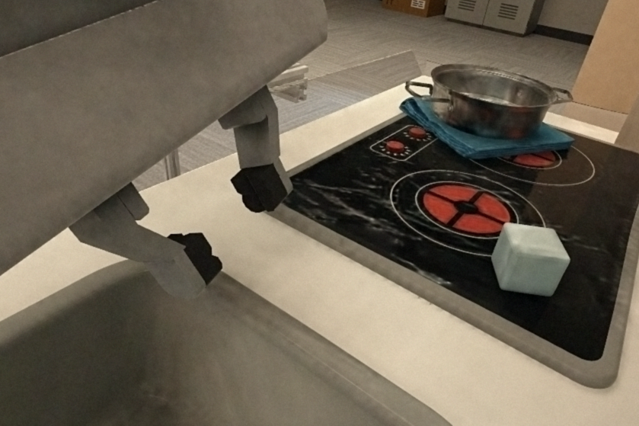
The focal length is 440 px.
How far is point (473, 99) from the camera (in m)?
0.315
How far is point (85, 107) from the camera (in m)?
0.110
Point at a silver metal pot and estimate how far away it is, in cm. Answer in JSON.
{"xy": [503, 97], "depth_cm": 39.3}
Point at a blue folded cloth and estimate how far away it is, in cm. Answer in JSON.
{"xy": [465, 142], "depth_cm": 32.2}
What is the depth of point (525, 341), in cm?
17.8
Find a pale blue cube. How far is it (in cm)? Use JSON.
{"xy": [545, 255], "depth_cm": 18.9}
